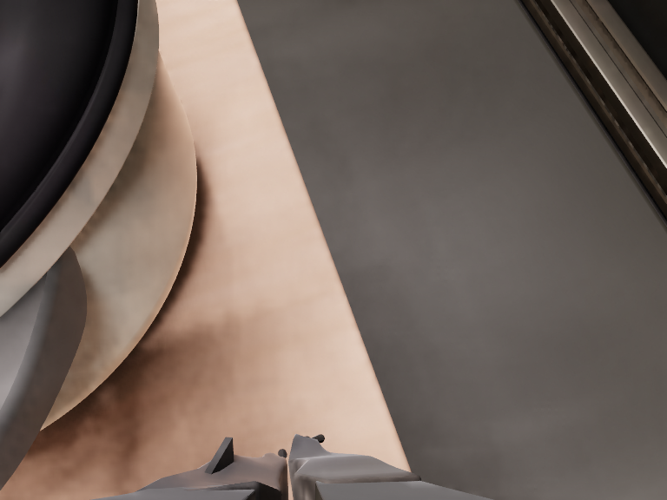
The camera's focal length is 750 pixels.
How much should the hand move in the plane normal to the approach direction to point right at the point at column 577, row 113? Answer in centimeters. right 10.1 and up 3.7
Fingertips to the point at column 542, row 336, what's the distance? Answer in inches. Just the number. 6.5
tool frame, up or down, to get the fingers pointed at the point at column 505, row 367 down
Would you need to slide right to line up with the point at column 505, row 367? Yes.
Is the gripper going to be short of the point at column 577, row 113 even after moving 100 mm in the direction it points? Yes.
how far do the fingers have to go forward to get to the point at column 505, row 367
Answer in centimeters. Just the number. 13.7
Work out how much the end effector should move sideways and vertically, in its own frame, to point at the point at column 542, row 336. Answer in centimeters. right 7.7 and down 3.4
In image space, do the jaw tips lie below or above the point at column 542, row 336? Below.
